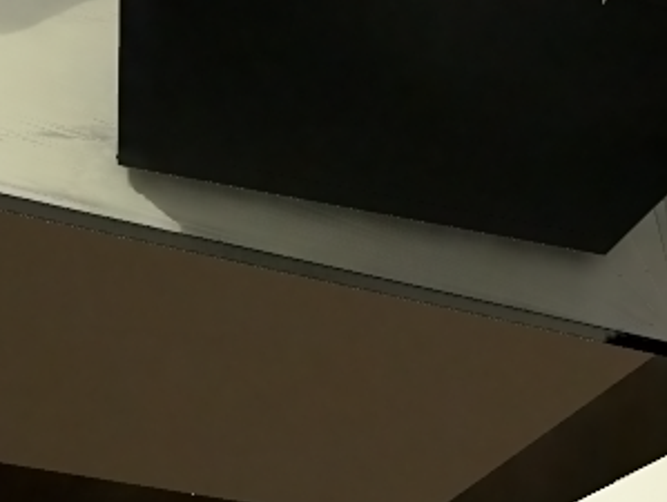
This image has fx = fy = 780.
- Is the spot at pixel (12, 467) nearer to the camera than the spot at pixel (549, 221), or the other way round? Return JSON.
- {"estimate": "spot at pixel (549, 221)"}
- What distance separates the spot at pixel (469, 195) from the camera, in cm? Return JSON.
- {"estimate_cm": 76.4}
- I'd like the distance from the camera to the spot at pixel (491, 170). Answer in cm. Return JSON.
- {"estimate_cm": 72.9}
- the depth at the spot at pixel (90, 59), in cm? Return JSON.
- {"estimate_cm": 83.8}
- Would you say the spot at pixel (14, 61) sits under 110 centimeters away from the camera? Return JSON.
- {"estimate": true}
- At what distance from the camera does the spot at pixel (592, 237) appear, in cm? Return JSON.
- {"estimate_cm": 81.5}
